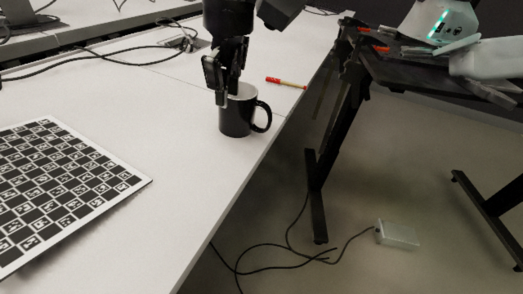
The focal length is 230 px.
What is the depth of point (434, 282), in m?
1.06
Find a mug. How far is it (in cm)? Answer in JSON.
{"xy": [235, 126], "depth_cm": 48.2}
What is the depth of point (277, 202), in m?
1.28
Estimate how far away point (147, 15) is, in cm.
106.1
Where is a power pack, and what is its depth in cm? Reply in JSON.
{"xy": [382, 234], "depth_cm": 112.3}
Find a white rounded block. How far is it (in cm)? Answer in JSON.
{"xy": [481, 67], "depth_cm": 55.1}
